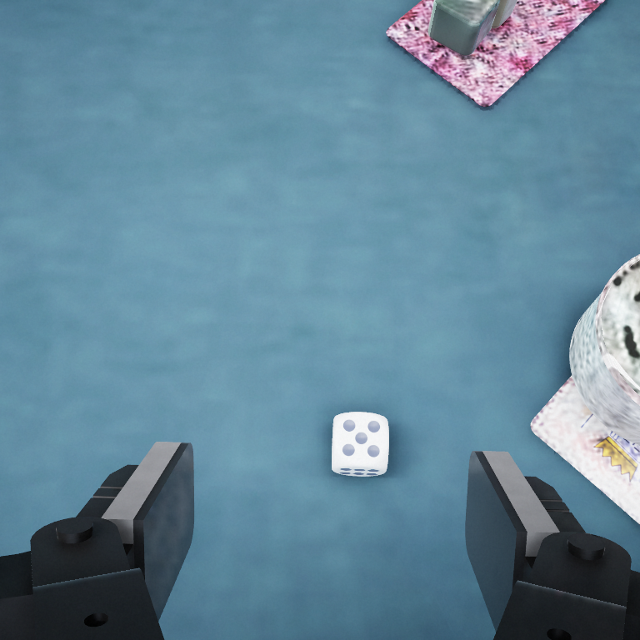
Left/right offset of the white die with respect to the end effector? 0.9 cm right.
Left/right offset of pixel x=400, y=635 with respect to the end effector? 2.1 cm right.
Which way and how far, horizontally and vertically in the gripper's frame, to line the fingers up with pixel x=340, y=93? 0.2 cm right, 9.6 cm up.
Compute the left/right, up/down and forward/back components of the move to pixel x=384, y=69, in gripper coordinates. 2.0 cm right, 10.6 cm up, 18.3 cm forward.
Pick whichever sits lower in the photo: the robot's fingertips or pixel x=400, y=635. Pixel x=400, y=635.
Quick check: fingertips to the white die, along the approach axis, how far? Roughly 8.0 cm.
